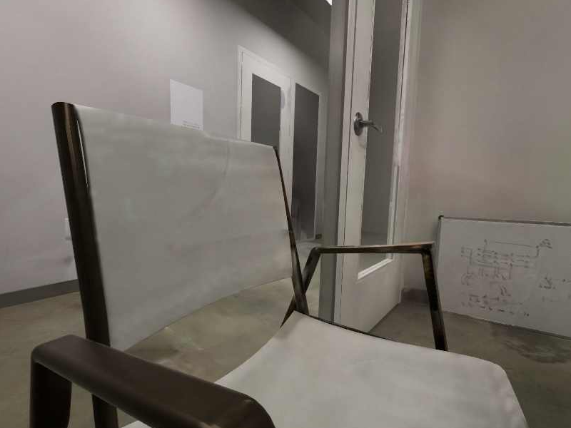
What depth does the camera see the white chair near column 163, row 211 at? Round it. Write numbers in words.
Forty centimetres
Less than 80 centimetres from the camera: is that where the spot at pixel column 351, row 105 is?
No
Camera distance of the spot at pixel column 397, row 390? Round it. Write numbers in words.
Forty-three centimetres
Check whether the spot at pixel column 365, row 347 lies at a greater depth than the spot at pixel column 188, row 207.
Yes
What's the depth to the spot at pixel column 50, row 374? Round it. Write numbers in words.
Twenty-five centimetres
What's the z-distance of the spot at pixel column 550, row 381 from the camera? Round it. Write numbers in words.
One hundred twenty-one centimetres
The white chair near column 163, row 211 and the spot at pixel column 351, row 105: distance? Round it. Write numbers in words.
Ninety-eight centimetres
